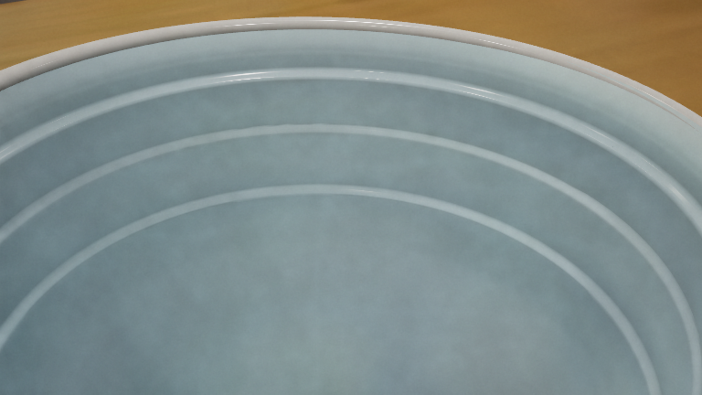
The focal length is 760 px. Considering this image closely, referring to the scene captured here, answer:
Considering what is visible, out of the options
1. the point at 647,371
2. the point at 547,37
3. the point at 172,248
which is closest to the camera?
the point at 647,371

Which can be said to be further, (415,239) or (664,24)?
(664,24)

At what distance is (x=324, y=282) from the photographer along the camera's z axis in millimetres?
137

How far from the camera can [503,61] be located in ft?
0.373

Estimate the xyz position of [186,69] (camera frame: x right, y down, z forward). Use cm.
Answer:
(-2.5, -2.0, 11.7)

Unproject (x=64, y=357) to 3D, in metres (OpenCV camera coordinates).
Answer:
(-0.042, 0.024, 0.111)

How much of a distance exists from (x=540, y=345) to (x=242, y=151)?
2.25 inches

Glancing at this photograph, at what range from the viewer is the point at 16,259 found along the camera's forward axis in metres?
0.100

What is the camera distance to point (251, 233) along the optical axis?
5.17 inches

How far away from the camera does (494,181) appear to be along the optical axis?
0.390ft

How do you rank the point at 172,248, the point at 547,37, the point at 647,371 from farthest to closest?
the point at 547,37
the point at 172,248
the point at 647,371

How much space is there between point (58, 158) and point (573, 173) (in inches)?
2.86

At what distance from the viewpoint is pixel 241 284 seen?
5.29 inches

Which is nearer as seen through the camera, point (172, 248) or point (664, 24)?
point (172, 248)

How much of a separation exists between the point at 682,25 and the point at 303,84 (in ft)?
1.456

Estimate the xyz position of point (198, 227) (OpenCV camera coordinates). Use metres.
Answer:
(-0.025, 0.005, 0.126)

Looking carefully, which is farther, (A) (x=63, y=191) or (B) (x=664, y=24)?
(B) (x=664, y=24)

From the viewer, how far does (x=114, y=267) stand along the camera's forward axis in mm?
118

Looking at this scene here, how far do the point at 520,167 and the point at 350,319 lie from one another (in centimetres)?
4.5

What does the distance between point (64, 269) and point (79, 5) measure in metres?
0.483

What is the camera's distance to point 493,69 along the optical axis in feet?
0.376

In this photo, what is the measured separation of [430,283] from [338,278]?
17mm

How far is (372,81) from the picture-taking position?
0.399 ft
